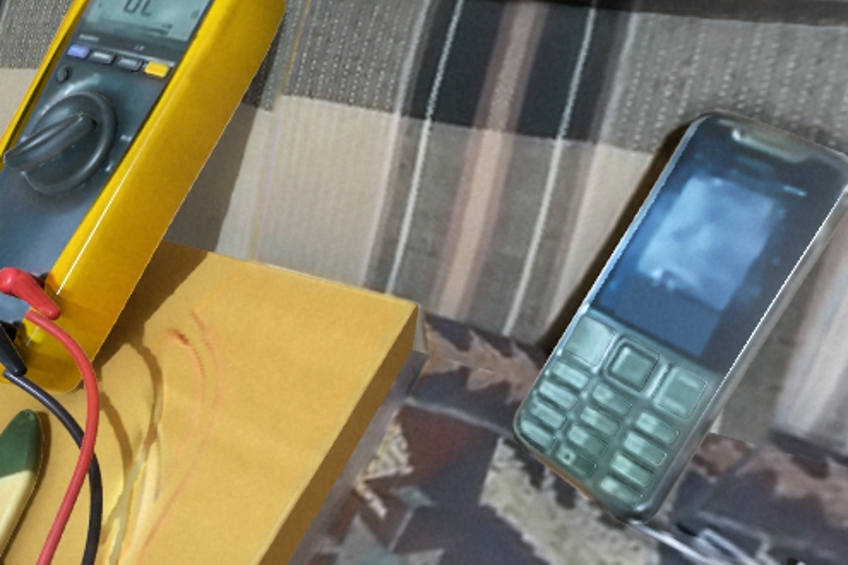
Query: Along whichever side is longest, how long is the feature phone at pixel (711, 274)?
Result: ~120 mm
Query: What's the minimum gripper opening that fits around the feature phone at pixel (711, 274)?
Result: ~48 mm
